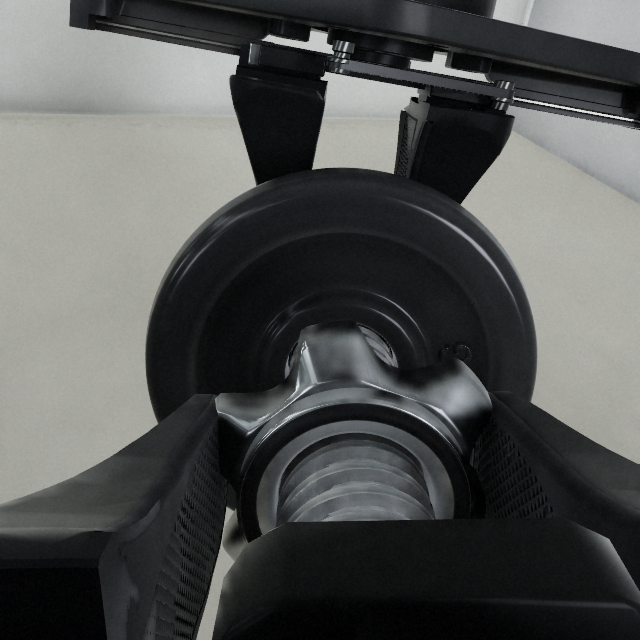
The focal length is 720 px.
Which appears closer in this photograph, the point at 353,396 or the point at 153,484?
the point at 153,484

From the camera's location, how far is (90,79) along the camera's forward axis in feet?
2.192

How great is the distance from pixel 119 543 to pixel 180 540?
0.034 m

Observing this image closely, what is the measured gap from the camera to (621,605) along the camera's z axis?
32 millimetres

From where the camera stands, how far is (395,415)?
0.356 feet

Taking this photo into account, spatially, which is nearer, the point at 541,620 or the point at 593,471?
the point at 541,620

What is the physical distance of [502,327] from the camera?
0.163 m

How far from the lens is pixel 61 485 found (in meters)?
0.085

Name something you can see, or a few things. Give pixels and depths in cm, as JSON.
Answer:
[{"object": "silver collar nut", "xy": [452, 408], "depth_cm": 11.5}]

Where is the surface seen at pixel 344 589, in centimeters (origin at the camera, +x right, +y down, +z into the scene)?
(0.1, 1.2, 3.3)

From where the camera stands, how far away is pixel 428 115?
181 millimetres

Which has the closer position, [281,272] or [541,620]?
[541,620]

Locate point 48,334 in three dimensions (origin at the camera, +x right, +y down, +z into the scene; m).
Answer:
(-0.145, 0.008, 0.386)

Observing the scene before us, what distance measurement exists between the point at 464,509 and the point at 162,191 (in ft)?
1.602

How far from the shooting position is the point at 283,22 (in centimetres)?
19.0

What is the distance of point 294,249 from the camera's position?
0.525ft

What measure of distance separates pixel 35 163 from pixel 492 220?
374 mm
